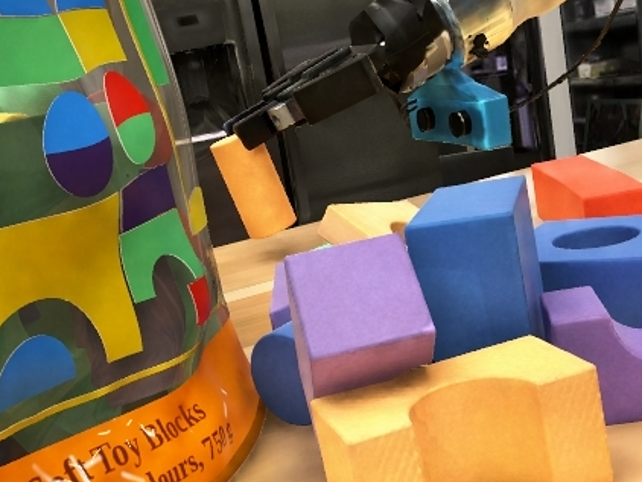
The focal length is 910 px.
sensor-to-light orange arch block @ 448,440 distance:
26.5 cm.
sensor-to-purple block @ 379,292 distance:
26.5 cm.
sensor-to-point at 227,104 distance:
257.9 cm.
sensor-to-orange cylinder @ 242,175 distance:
65.4 cm.
